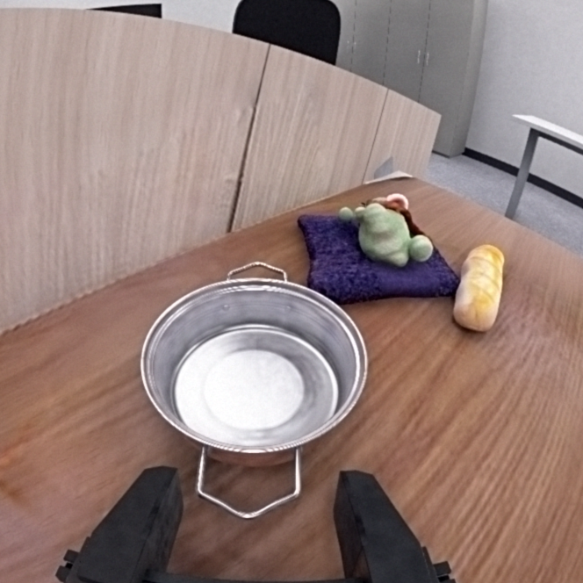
What's the range from the camera to the spot at pixel <15, 494> in cm? Roughly is fine. 11 cm
Camera distance of the green plush toy at <392, 247> in cm? Roughly is fine. 22 cm
the camera and the silver pot at <252, 381> less than 40 cm apart? (yes/no) Yes
Give me the range from the camera to the spot at pixel <223, 537>. Measure in cm. Roughly is fine. 11 cm
i need the depth for the yellow toy bread at <477, 304>
Measure in cm. Roughly is fine. 20 cm
The spot at pixel <50, 106> is how far from the camera in cm? Roughly is fine. 14 cm
